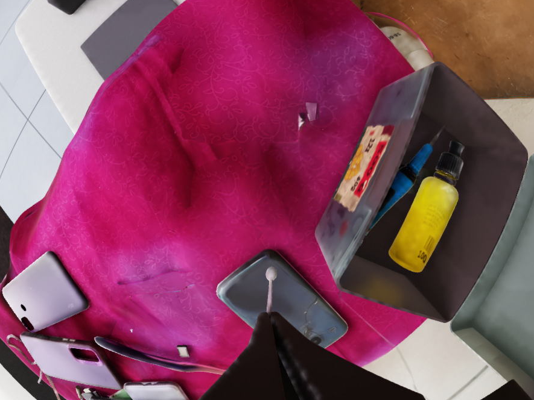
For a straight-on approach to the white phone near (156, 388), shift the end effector 10.8 cm to the left and 19.8 cm down.
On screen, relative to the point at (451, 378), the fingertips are higher.
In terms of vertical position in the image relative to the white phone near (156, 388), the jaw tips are further up.
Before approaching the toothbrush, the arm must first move 8.2 cm to the left and 14.7 cm down.
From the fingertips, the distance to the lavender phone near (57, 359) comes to 34.6 cm.
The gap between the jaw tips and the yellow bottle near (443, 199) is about 15.3 cm.
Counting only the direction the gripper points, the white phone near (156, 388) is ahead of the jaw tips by 9.6 cm.
